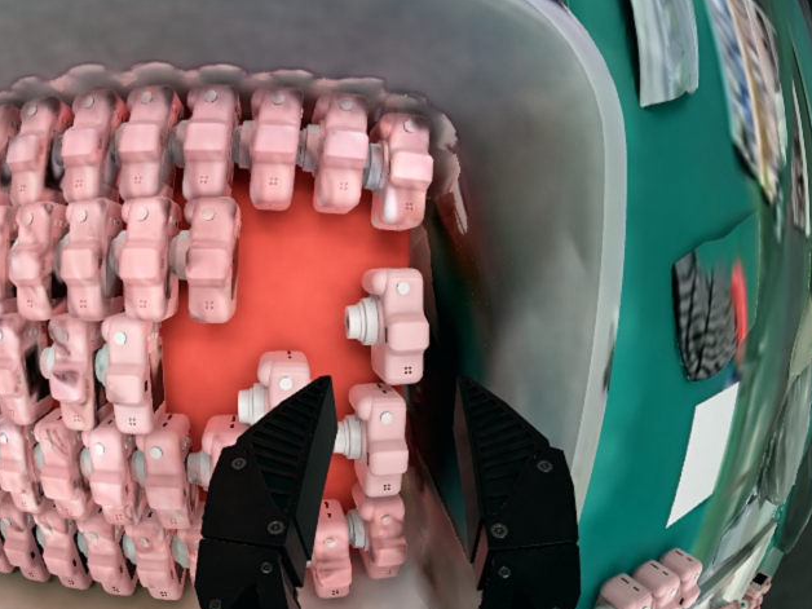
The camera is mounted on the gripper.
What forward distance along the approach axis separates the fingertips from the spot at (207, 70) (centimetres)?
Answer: Looks like 13.1 centimetres.
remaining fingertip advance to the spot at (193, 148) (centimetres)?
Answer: 10.4 centimetres along the approach axis.
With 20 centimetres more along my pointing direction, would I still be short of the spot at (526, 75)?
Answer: No
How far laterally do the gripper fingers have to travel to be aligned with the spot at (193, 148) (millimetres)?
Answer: Best guess: 124 millimetres left.
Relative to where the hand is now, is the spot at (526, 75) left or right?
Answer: Right, that's it.
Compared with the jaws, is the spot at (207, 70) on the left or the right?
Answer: Hmm, left.
